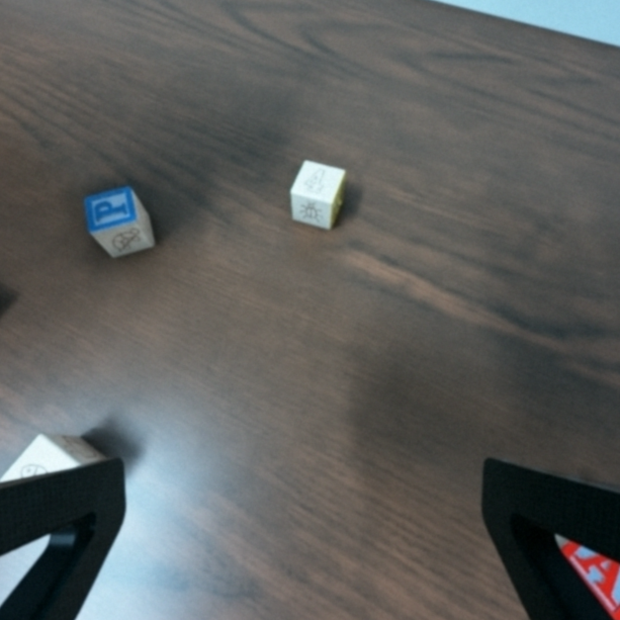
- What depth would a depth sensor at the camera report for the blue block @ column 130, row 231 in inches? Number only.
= 9.0
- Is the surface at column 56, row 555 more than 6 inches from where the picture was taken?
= No
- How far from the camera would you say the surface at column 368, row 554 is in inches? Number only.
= 6.8
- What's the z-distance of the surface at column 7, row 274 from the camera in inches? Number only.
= 9.4
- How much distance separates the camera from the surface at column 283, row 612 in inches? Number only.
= 6.4
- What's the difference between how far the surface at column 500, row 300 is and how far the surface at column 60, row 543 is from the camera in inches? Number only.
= 6.4
